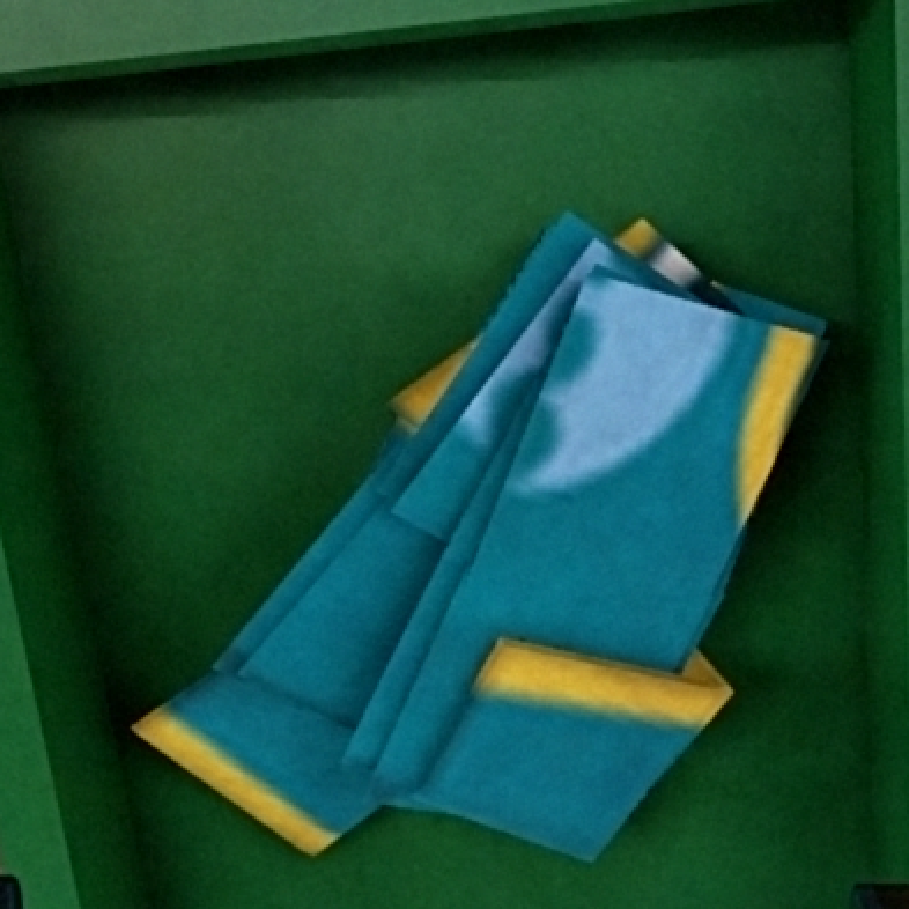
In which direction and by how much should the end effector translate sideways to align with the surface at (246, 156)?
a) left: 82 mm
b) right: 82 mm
a
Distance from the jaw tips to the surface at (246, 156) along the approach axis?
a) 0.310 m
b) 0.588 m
a
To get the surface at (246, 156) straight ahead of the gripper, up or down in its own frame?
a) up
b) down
a
